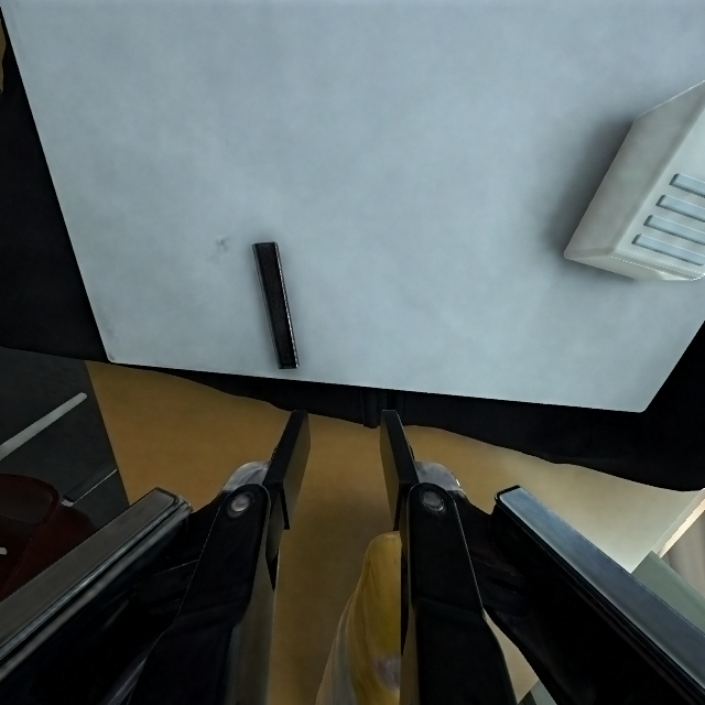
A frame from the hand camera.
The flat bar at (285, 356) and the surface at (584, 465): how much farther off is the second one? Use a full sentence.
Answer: Subtracting the depth of the flat bar at (285, 356) from that of the surface at (584, 465) gives 4.2 centimeters.
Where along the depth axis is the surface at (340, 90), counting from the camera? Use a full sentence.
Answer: The estimated depth of the surface at (340, 90) from the camera is 7.7 centimeters.
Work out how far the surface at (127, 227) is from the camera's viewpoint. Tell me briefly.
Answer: The surface at (127, 227) sits 9.1 centimeters from the camera.
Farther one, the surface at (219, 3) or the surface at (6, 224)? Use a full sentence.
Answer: Given the surface at (219, 3) and the surface at (6, 224), the farther one from the lens is the surface at (6, 224).
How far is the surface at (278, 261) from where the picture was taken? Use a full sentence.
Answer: The surface at (278, 261) has a depth from the camera of 9.3 centimeters.
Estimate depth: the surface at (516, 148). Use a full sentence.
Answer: From the look of it, the surface at (516, 148) is 8.3 centimeters from the camera.
